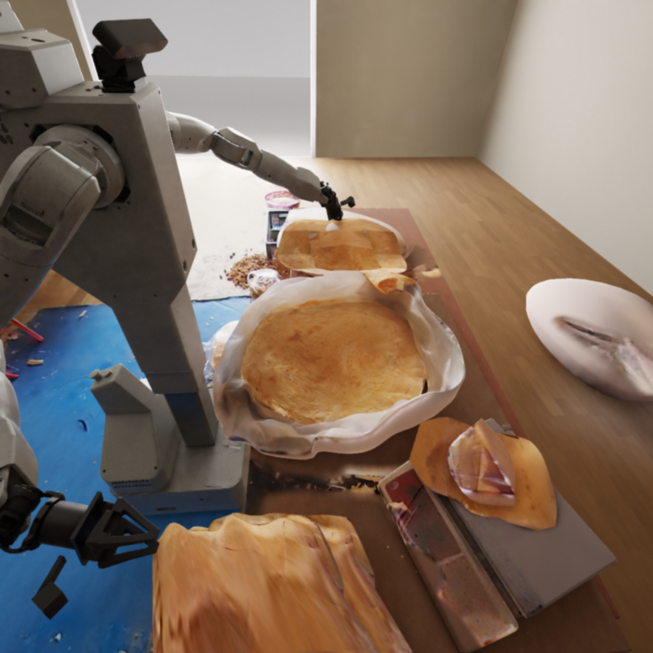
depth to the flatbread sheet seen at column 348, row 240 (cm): 161.2
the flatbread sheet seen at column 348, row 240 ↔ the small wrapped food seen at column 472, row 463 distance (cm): 109.3
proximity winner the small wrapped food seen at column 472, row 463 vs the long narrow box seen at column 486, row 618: long narrow box
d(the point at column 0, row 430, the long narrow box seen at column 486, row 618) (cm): 87.9
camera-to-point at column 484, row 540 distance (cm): 70.9
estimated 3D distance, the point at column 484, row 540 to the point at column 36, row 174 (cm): 103.2
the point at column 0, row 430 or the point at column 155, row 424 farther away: point at column 155, row 424
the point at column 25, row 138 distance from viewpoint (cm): 70.9
